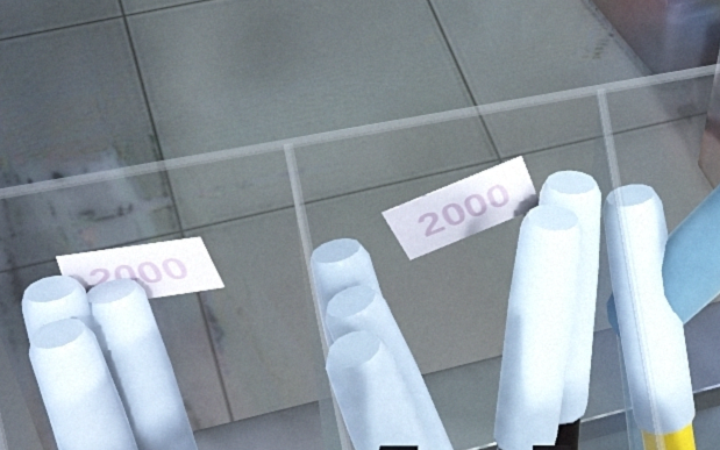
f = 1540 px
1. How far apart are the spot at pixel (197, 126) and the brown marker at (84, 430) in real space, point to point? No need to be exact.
approximately 6 feet
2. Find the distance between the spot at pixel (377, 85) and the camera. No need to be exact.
approximately 7 feet
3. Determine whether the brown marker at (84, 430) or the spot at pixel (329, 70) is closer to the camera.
the brown marker at (84, 430)
